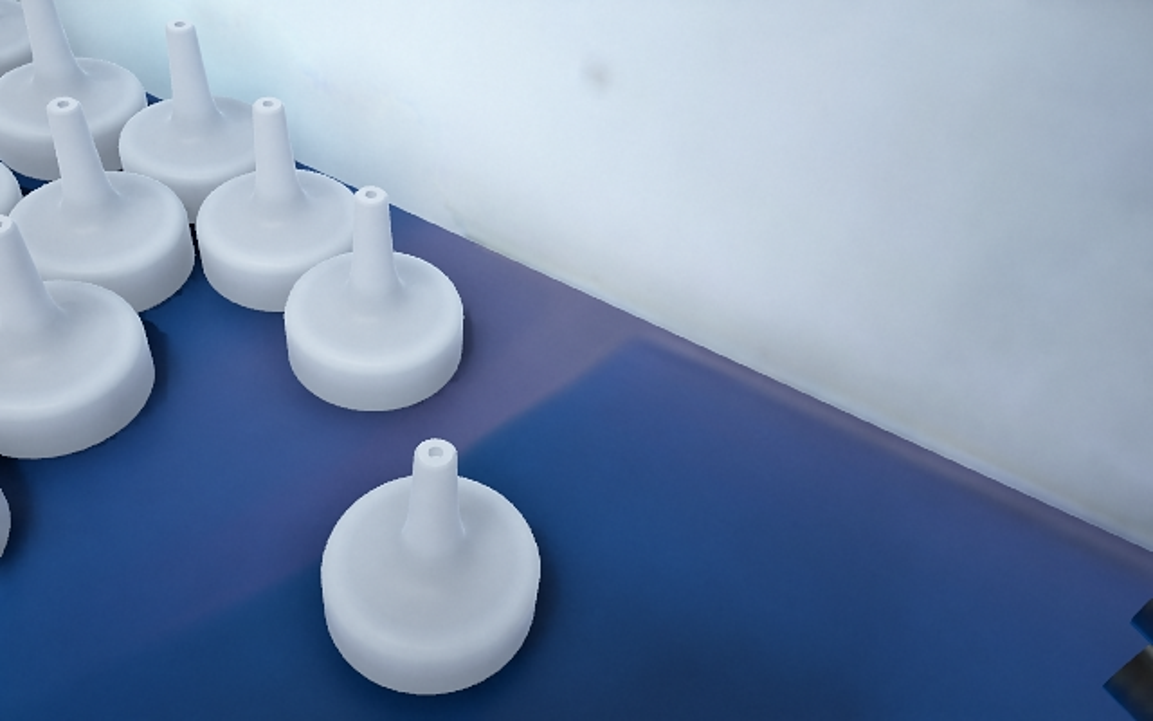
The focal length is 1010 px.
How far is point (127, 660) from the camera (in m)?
0.144
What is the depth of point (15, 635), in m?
0.145
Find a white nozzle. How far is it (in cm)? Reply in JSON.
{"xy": [431, 547], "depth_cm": 13.9}
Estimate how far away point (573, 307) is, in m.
0.206
